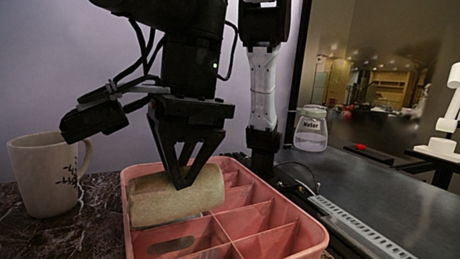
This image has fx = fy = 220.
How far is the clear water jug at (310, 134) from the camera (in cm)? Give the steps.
Real size ≈ 12.6 cm
Edge pixels: (309, 151), (312, 118)
Size in pixels = √((312 - 309)² + (151 - 118)²) = 33 px
Distance = focal length × real size / size in pixels = 220 × 12.6 / 33 = 84.0 cm
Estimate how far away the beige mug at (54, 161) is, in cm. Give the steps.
Real size ≈ 15.6 cm
Edge pixels: (46, 131), (67, 211)
Size in pixels = √((67 - 46)² + (211 - 131)²) = 83 px
Distance = focal length × real size / size in pixels = 220 × 15.6 / 83 = 41.3 cm
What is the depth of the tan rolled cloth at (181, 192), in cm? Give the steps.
Real size ≈ 10.4 cm
Edge pixels: (126, 204), (224, 183)
Size in pixels = √((224 - 126)² + (204 - 183)²) = 100 px
Distance = focal length × real size / size in pixels = 220 × 10.4 / 100 = 22.9 cm
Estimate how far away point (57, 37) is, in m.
0.53
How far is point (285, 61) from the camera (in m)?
0.79
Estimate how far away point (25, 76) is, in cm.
52.7
